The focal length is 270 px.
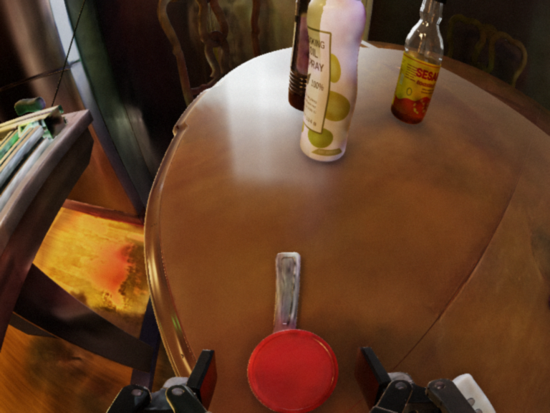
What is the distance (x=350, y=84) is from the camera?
0.718ft

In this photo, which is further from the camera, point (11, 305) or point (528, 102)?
point (528, 102)

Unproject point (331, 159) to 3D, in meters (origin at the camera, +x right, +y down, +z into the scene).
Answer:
(0.061, -0.051, 0.282)

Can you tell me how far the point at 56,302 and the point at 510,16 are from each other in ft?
6.680

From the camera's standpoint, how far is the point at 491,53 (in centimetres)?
84.8

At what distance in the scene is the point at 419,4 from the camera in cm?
91.8

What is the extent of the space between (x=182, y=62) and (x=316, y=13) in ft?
2.934

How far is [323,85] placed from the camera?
0.222m

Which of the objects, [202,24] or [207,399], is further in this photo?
[202,24]

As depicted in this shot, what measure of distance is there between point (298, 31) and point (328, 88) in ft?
0.404

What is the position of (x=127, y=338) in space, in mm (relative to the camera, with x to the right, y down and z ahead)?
(-375, 335, 553)

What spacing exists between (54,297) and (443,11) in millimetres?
1762

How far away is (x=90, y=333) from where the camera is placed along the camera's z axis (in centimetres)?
41.3

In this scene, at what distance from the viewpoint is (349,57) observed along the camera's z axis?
19.9 centimetres

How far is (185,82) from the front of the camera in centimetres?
93.3

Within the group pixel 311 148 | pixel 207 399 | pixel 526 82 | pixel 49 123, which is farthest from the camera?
pixel 526 82

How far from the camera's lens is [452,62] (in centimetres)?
65.0
